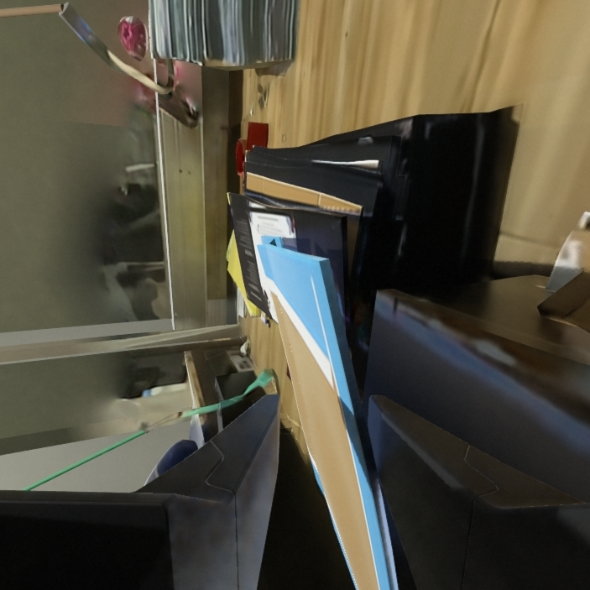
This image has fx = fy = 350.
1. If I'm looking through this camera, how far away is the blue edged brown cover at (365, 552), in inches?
approx. 5.6 inches
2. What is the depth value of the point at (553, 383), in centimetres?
approx. 13.2 centimetres
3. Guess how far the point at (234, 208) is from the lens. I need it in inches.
approx. 25.4 inches
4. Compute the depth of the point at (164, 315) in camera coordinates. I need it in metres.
approx. 1.302 metres
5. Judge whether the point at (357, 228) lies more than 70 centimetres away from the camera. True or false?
false
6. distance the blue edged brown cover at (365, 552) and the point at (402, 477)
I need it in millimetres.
approx. 92 millimetres
